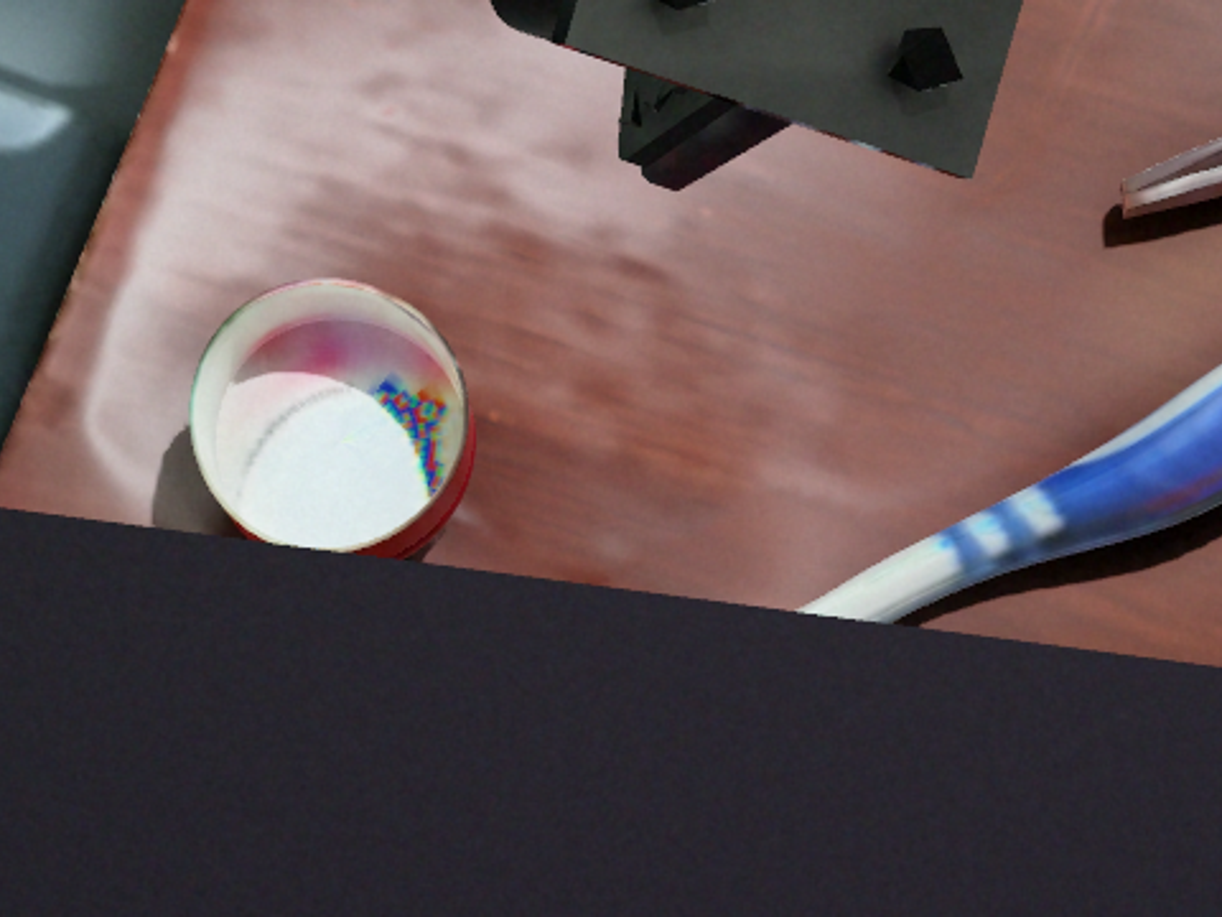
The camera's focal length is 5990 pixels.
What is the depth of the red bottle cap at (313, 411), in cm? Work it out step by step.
Physical size ≈ 3.2 cm
Endpoints: (191, 395), (475, 433)
Size in pixels = √((475 − 191)² + (433 − 395)²) = 287 px
Depth = focal length × physical size / size in pixels = 5990 × 3.2 / 287 = 66.8 cm
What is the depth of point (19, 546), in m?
0.250
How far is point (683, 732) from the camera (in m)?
0.248
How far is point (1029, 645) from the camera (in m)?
0.248
